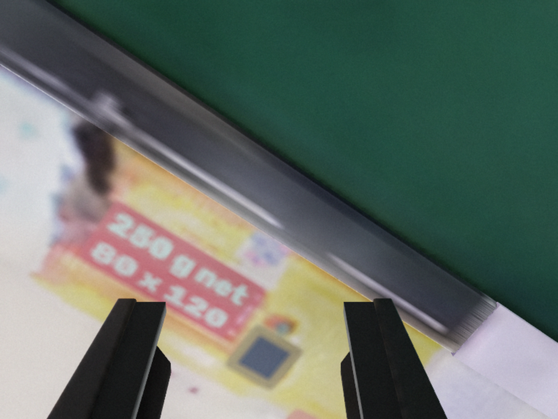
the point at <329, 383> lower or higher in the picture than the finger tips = lower
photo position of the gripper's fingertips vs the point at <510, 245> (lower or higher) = lower
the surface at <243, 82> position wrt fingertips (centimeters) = left 0.4, up 5.5, forward 4.5
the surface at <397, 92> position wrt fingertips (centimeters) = right 4.1, up 5.2, forward 4.9
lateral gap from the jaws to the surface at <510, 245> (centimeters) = right 8.3
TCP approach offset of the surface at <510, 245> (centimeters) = 5.1
